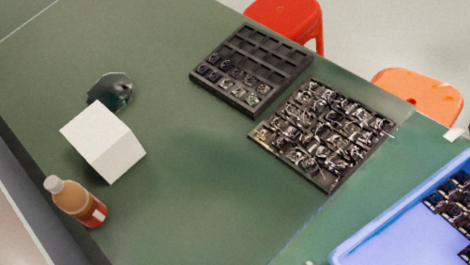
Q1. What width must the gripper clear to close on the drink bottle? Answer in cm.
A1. Approx. 6.4 cm

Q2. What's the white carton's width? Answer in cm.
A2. Approx. 12.3 cm

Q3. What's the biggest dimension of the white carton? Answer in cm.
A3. Approx. 18.2 cm

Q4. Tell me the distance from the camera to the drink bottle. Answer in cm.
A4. Approx. 72.8 cm

